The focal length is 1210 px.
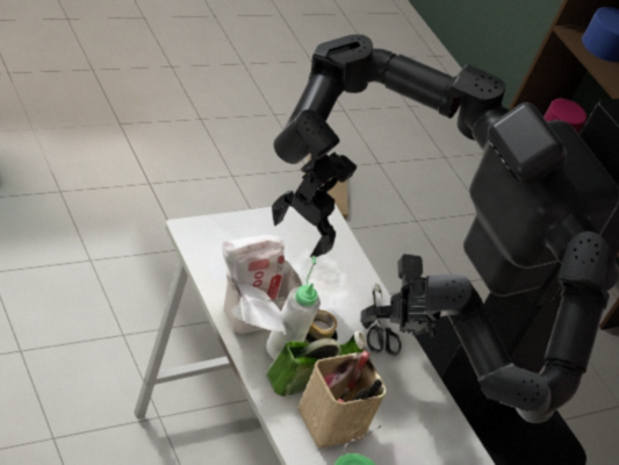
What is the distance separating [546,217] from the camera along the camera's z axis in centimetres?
246.1

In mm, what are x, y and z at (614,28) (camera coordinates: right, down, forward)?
(1019, -680, 4015)

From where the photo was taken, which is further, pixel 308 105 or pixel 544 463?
pixel 544 463

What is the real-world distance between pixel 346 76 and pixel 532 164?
53.2 centimetres

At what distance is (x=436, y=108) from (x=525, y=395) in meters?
0.722

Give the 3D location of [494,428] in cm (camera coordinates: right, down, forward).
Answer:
(49.4, 52.3, 322.2)

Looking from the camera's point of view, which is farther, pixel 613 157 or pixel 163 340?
pixel 163 340

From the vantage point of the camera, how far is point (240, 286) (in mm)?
2580

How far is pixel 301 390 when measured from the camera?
260.2cm

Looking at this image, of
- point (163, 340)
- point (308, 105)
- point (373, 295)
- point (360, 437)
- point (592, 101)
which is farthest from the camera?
point (592, 101)

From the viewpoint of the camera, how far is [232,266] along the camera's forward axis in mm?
2586

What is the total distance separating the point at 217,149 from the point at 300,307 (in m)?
1.777

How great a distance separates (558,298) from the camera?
2867 mm

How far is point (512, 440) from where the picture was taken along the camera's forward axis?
3.212 m

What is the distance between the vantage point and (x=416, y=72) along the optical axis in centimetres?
269.7

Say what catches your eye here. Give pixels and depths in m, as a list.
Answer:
- tape roll (324, 348): 2.575 m
- black handled scissors (397, 337): 2.794 m
- white packet (265, 316): 2.550 m

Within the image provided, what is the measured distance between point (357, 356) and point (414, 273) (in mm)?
227

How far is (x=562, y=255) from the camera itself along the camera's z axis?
2.453 meters
